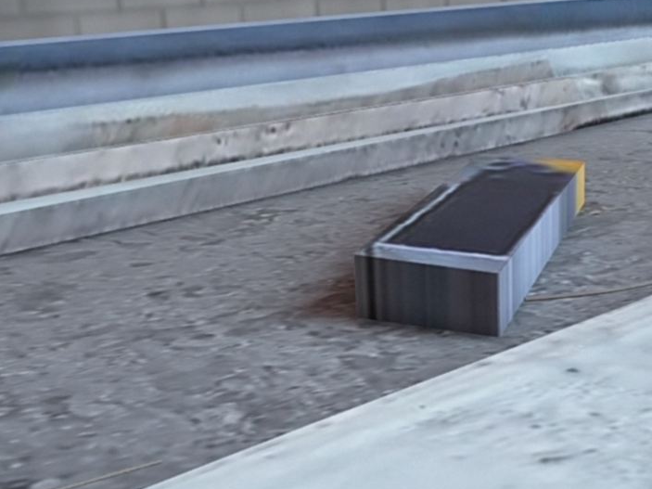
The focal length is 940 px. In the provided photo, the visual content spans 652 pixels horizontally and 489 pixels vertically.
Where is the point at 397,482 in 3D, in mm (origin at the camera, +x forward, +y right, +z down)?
(146, 11, 37)

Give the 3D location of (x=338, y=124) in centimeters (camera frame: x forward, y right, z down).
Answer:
(48.1, 0.7, -6.1)

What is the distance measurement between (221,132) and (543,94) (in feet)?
0.750

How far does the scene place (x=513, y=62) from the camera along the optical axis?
22.30 inches

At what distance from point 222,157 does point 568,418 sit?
0.302 meters

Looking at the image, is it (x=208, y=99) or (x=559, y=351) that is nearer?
(x=559, y=351)

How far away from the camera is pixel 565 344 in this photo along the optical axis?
19.6 centimetres

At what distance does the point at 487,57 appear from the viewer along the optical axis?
1.823 feet

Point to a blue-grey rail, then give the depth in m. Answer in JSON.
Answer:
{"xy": [29, 76], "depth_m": 0.408}

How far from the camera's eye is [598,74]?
23.80 inches

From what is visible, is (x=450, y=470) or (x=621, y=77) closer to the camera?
(x=450, y=470)

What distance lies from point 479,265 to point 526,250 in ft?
0.107

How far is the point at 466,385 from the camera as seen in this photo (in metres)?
0.179

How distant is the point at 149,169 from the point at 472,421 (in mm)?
284

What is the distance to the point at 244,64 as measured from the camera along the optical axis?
1.537ft

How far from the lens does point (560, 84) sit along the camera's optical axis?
0.583 metres

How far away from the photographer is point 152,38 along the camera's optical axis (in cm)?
43.8

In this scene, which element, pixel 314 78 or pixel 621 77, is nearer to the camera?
pixel 314 78
